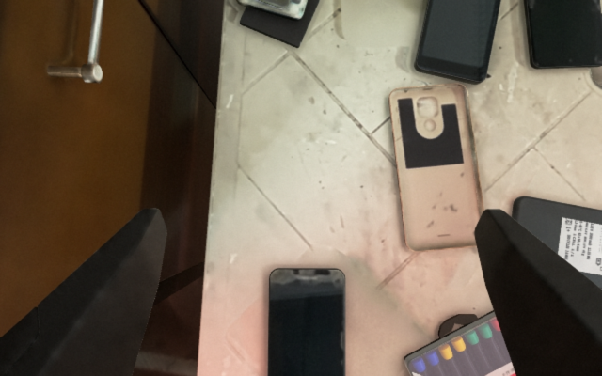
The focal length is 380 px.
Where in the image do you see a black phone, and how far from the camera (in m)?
[466, 39], 0.373 m

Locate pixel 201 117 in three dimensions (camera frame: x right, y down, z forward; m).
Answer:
(-0.174, -0.125, 0.660)

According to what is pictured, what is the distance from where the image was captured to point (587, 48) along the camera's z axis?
378 millimetres

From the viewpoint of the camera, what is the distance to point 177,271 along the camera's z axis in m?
0.562

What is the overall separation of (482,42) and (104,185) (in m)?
0.385

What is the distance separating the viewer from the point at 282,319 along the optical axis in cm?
34.9

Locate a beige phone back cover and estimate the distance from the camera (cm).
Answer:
(425,185), 36.9 cm

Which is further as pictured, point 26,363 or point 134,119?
point 134,119

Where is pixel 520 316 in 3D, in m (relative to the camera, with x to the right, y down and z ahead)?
(0.051, 0.030, 0.086)

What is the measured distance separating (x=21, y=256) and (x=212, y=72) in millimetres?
551

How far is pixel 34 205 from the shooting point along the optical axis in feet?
0.808

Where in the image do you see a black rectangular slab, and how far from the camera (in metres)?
(288, 34), 0.376 metres

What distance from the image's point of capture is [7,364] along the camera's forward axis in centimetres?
6.2

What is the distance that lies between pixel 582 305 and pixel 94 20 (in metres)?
0.301

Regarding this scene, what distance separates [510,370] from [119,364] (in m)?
0.367

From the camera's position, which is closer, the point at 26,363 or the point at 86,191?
the point at 26,363

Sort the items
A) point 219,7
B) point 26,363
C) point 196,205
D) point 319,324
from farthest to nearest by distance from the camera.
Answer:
1. point 219,7
2. point 196,205
3. point 319,324
4. point 26,363

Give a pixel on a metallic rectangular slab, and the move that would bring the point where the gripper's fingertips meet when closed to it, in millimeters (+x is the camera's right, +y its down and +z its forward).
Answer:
(294,13), offset (-12, -181, 266)

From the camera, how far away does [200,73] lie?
2.099ft

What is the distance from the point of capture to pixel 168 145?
0.498 metres

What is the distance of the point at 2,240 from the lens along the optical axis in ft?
0.724
